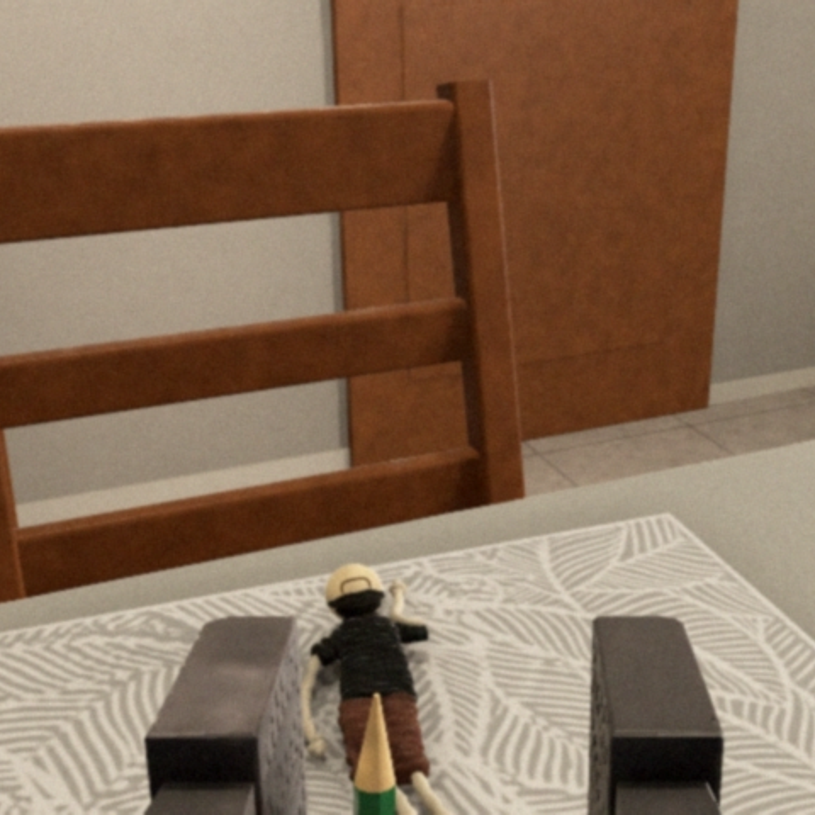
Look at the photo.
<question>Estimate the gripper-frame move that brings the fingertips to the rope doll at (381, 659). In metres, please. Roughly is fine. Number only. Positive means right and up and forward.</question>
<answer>-0.04, -0.19, 0.35</answer>
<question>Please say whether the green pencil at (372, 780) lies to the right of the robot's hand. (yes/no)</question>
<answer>no</answer>
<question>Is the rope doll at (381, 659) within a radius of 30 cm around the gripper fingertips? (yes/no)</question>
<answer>no</answer>
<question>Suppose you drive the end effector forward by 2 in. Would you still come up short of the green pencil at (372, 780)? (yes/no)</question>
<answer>yes</answer>
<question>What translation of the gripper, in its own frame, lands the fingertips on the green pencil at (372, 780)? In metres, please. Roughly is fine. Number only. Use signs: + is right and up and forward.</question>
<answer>-0.02, -0.07, 0.09</answer>
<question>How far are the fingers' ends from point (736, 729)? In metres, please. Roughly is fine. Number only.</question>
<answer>0.40</answer>
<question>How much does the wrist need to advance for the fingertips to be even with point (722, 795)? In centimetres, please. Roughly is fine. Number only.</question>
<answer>29</answer>
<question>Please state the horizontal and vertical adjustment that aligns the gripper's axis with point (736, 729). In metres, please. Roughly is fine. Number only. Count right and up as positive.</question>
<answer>0.09, -0.21</answer>
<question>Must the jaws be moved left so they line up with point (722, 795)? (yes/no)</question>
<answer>no</answer>
